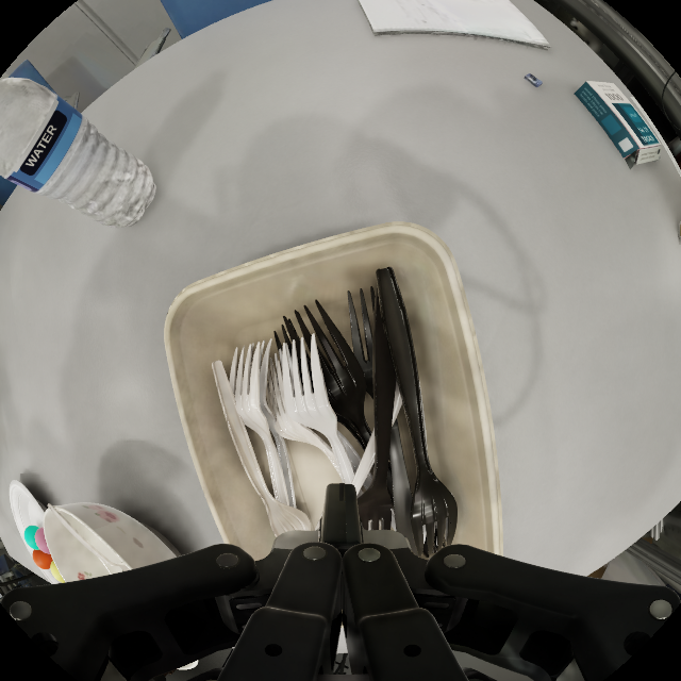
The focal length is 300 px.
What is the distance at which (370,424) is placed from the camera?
171mm

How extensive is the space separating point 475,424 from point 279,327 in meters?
0.123

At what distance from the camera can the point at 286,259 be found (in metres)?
0.130

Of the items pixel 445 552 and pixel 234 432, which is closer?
pixel 445 552

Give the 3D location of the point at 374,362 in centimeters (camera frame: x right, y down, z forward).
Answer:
(1.7, 1.1, 15.0)

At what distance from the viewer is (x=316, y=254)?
131 mm

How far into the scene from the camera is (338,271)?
0.480 ft

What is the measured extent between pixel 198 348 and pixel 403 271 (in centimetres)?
12.0

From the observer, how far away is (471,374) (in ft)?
0.391

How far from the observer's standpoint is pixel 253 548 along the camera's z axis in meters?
0.143

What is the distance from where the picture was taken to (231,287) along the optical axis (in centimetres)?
14.2

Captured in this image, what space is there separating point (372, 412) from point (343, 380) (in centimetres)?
3.7

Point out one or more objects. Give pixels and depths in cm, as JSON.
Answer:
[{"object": "black plastic fork", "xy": [377, 507], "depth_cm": 15.7}, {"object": "white plastic fork", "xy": [311, 405], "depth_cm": 14.1}, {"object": "clear plastic water bottle", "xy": [73, 161], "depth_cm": 10.8}]

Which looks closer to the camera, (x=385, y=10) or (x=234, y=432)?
(x=234, y=432)

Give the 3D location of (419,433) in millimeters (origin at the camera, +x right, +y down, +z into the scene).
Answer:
(43, 51, 152)

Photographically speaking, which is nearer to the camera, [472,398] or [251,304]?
[472,398]

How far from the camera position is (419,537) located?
5.53 inches

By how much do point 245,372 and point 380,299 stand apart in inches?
3.29
